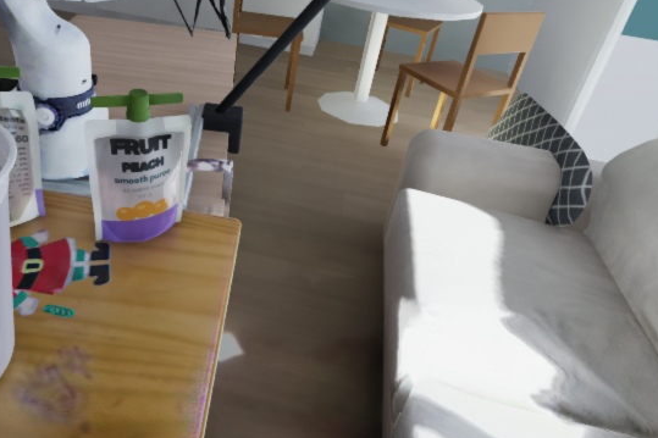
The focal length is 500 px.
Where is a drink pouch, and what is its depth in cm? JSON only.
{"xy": [141, 173], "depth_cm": 37.5}
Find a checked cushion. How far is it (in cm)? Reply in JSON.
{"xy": [571, 188], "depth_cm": 154.5}
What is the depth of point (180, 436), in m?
0.276
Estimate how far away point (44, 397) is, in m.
0.286
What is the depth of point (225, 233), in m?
0.433
